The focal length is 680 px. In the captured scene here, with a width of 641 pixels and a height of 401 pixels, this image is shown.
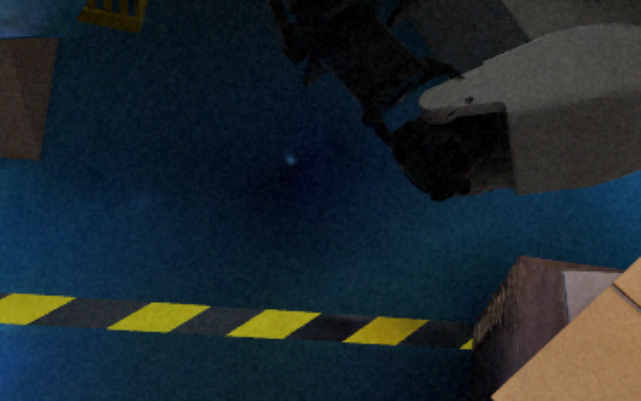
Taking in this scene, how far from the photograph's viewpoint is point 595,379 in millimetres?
748

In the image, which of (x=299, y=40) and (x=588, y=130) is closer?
(x=588, y=130)

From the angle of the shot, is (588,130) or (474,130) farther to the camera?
(474,130)

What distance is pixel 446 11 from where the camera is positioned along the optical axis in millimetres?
1077

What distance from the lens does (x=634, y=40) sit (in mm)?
494

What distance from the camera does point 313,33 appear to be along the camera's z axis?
0.523m

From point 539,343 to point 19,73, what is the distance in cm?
70.5

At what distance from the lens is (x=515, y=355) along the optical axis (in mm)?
865

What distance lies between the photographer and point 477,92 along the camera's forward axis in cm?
49.8

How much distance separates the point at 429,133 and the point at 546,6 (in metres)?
0.584

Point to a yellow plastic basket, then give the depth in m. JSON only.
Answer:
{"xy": [132, 25], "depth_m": 1.098}

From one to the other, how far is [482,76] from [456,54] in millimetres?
604

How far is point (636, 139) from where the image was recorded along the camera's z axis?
0.492 meters

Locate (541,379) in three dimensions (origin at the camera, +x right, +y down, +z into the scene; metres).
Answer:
(0.245, 0.198, 0.751)

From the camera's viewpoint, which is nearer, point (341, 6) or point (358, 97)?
point (341, 6)

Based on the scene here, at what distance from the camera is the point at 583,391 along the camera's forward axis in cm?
74.2

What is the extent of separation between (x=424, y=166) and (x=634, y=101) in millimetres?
152

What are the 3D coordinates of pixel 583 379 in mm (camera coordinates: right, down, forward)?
(291, 198, 748)
